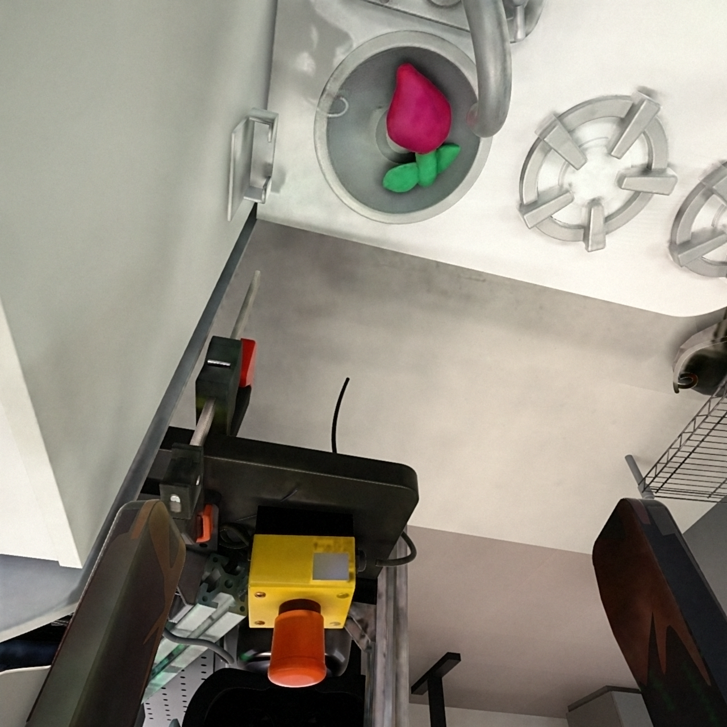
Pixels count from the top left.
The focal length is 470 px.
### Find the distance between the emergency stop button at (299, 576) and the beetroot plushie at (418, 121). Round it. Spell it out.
Thirty-seven centimetres

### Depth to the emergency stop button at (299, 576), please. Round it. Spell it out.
Thirty-two centimetres

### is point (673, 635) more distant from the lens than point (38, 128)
Nope

